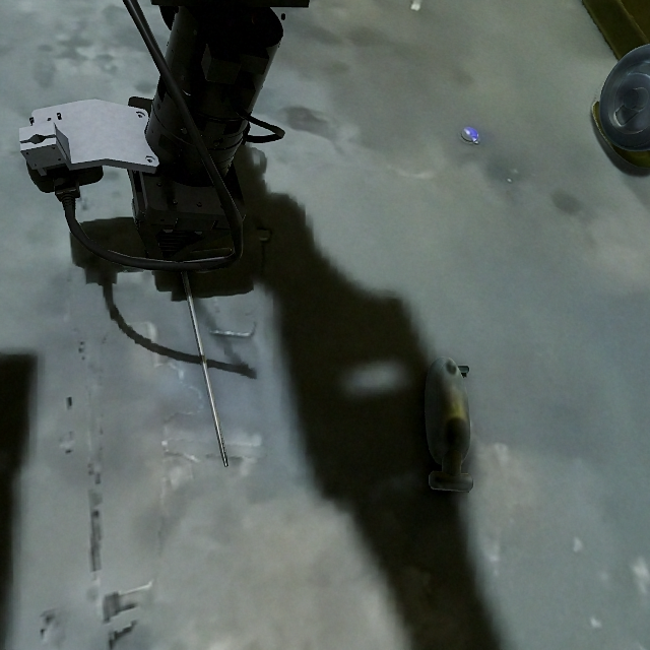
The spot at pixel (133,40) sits 60 centimetres from the camera.
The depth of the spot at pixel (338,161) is 57 centimetres.
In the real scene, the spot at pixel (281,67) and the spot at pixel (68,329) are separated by 38 centimetres, point to point.
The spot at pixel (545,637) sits 39 centimetres from the camera.
